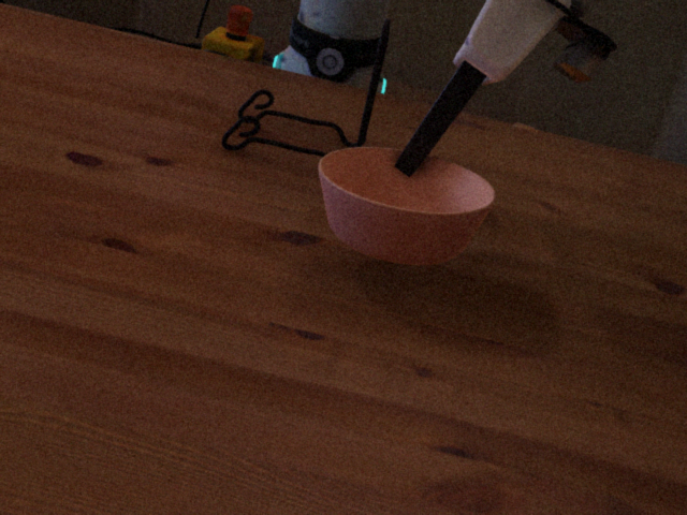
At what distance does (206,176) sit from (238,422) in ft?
1.081

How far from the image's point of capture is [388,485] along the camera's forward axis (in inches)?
23.86

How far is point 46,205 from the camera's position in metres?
0.815

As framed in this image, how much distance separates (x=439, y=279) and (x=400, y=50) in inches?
41.86

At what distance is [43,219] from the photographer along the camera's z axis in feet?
2.608

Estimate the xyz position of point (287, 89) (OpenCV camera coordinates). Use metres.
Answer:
(-0.058, -0.173, 1.135)

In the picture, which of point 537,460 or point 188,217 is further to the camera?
point 188,217

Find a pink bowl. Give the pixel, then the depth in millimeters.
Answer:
[436,200], 842 millimeters

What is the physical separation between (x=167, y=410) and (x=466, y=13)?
129.2 centimetres

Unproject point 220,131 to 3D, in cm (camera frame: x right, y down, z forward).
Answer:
(-11.2, -11.5, 100.3)

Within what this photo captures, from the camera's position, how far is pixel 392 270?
829mm

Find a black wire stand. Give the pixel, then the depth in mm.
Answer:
[367, 109], 940 mm

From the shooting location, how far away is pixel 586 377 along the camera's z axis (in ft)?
2.453

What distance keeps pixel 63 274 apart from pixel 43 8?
47.33 inches

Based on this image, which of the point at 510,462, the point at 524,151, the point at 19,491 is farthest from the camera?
the point at 524,151

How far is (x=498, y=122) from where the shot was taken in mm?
1171

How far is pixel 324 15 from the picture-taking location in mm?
1349

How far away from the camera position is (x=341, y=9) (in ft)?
4.395

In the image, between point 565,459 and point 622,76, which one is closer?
point 565,459
